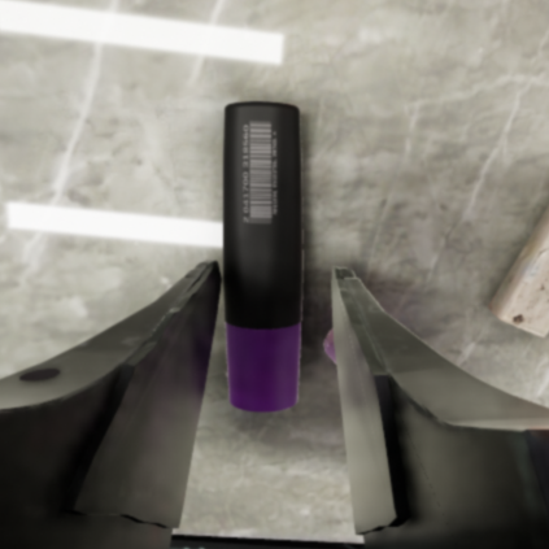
Query: So how far away from us is the surface at (x=79, y=526) in this picture?
a. 3.1 cm
b. 6.9 cm
Result: b
Query: What's the camera depth reading for the surface at (x=144, y=18)?
a. 33.1 cm
b. 13.8 cm
c. 8.9 cm
d. 21.4 cm
Result: b
Query: Which has the lower depth value, the surface at (x=314, y=87) or the surface at (x=13, y=262)?
a. the surface at (x=314, y=87)
b. the surface at (x=13, y=262)
Result: a
Query: From the camera's point of view, is the surface at (x=504, y=487) more than 8 cm away?
a. Yes
b. No
Result: b
Query: Please report the distance between the lens and the surface at (x=309, y=13).
a. 6.8 cm
b. 3.5 cm
c. 26.6 cm
d. 13.5 cm
Result: d
Query: What's the camera depth reading for the surface at (x=379, y=91)?
a. 14.1 cm
b. 8.2 cm
Result: a
